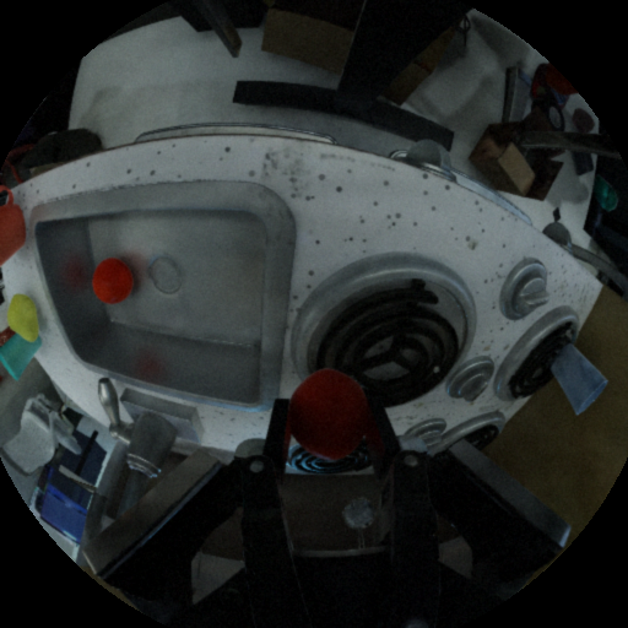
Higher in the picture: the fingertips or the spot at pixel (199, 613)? The fingertips are higher in the picture.
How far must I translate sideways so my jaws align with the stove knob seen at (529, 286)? Compared with the fingertips, the stove knob seen at (529, 286) sits off to the side by 146 millimetres right.
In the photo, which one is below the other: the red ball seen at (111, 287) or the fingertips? The fingertips appear below the red ball seen at (111, 287) in the photo.
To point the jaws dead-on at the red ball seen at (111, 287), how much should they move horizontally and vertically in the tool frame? You point straight at the red ball seen at (111, 287) after moving 196 millimetres left and 53 millimetres up.
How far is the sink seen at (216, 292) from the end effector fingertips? The gap from the gripper tips to the sink seen at (216, 292) is around 152 millimetres.
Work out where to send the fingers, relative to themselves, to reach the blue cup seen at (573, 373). Getting the fingertips onto the blue cup seen at (573, 373) requires moving 245 millimetres right, 14 millimetres down and 9 millimetres forward.
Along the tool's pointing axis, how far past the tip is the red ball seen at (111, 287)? To be level with the red ball seen at (111, 287), the gripper must still advance 71 millimetres.
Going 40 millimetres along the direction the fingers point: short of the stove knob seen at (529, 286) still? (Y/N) N
